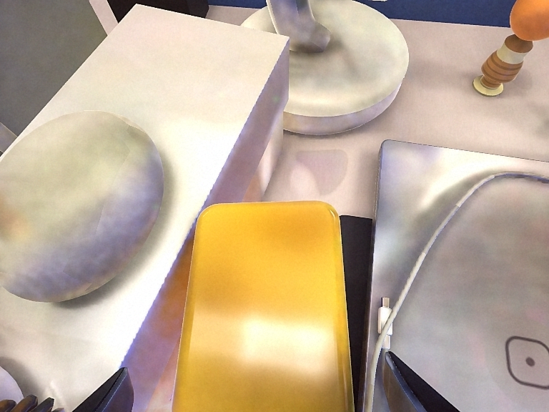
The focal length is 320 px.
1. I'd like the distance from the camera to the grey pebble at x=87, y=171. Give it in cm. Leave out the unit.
11.8
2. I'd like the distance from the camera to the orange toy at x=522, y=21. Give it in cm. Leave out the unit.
26.3
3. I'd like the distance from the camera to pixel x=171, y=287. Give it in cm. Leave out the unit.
14.6
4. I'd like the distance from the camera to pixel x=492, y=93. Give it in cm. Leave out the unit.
33.1
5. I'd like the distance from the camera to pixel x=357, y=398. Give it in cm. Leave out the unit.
21.5
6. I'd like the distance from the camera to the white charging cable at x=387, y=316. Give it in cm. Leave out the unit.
21.1
